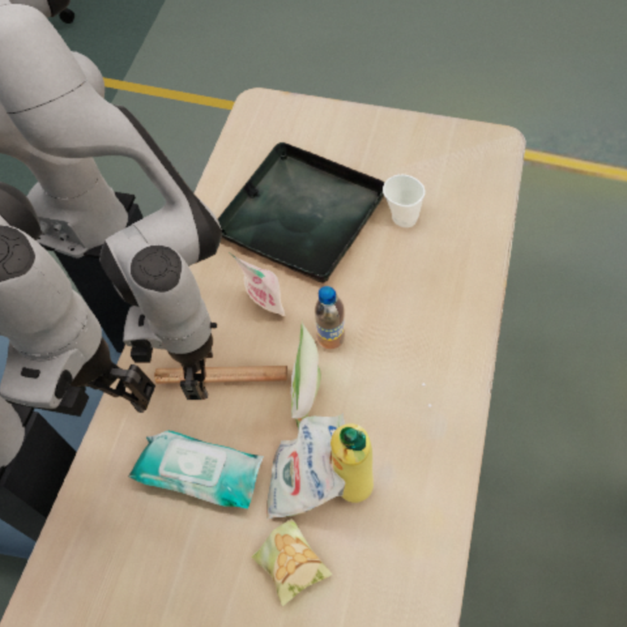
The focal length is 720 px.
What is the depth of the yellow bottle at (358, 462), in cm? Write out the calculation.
True size ≈ 6.0 cm
Opposite edges: (333, 463), (372, 462)
Apparent size = √((372 − 333)² + (463 − 462)²) = 39 px
Depth = focal length × true size ÷ apparent size = 720 × 6.0 ÷ 39 = 110.8 cm
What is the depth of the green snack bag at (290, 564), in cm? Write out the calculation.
True size ≈ 10.1 cm
Opposite edges: (271, 533), (305, 587)
Apparent size = √((305 − 271)² + (587 − 533)²) = 64 px
Depth = focal length × true size ÷ apparent size = 720 × 10.1 ÷ 64 = 113.6 cm
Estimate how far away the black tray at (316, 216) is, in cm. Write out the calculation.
True size ≈ 27.6 cm
Opposite edges: (244, 184), (358, 234)
Apparent size = √((358 − 244)² + (234 − 184)²) = 124 px
Depth = focal length × true size ÷ apparent size = 720 × 27.6 ÷ 124 = 160.3 cm
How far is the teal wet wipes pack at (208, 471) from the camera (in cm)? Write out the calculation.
True size ≈ 20.1 cm
Opposite edges: (141, 452), (254, 484)
Apparent size = √((254 − 141)² + (484 − 452)²) = 117 px
Depth = focal length × true size ÷ apparent size = 720 × 20.1 ÷ 117 = 123.7 cm
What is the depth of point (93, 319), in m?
0.83
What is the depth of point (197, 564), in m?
1.17
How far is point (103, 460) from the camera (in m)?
1.26
